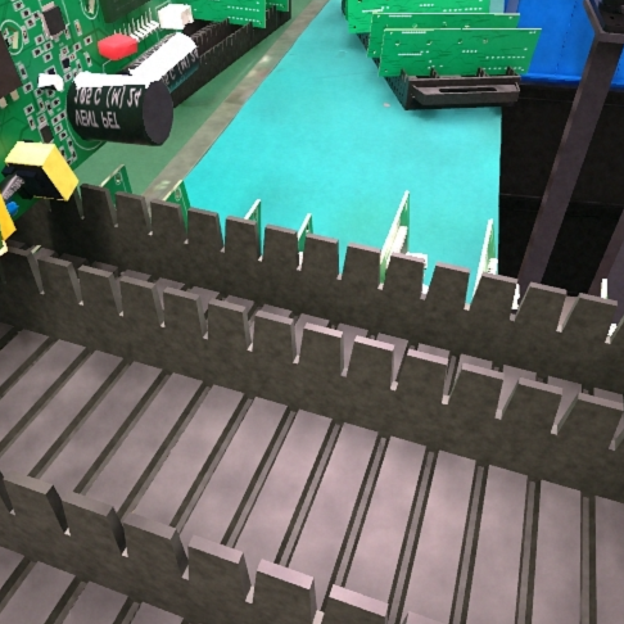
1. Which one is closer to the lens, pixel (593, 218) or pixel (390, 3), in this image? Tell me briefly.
Closer: pixel (390, 3)
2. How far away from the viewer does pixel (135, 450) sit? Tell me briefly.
6.1 inches.
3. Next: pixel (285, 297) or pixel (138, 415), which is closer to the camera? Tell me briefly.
Pixel (138, 415).
